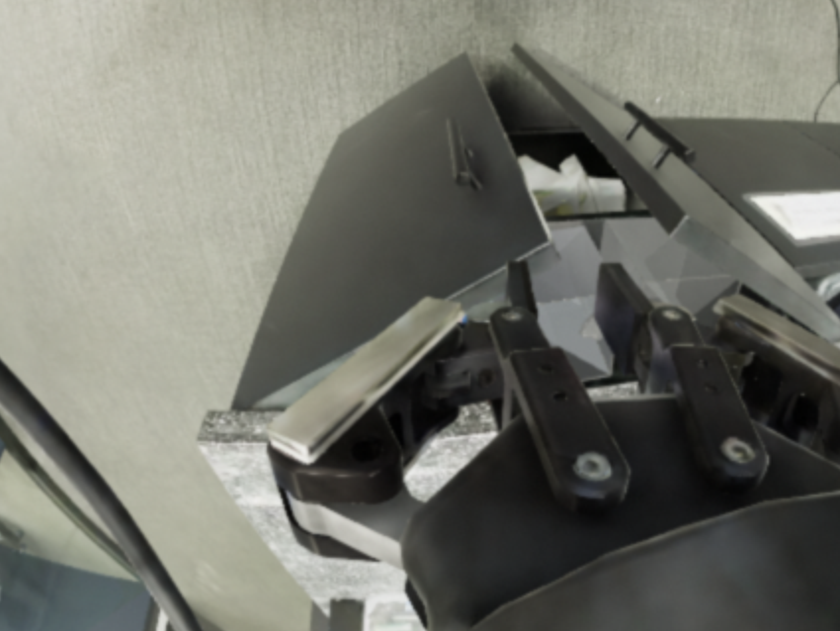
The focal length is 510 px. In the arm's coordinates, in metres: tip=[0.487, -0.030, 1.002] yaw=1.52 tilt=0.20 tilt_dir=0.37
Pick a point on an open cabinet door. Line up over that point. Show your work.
Open cabinet door: pixel (623, 149)
Going straight down, the gripper lands at: (448, 14)
Gap right in the image ≈ 0.123 m
Gap up in the image ≈ -0.046 m
Image right, in the arm's axes = (cos(yaw), sin(yaw)) = (cos(1.52), sin(1.52)) = (0.051, 0.999)
Image up, in the arm's axes = (-sin(yaw), cos(yaw)) = (-0.999, 0.051)
Move = gap right · image right + gap up · image up = 0.123 · (0.051, 0.999) + (-0.046) · (-0.999, 0.051) = (0.052, 0.121) m
New position = tip + move = (0.487, -0.030) + (0.052, 0.121) = (0.539, 0.091) m
Distance to move = √(0.052² + 0.121²) = 0.132 m
Already lined up (within 0.02 m)? 0.132 ≥ 0.02, so no
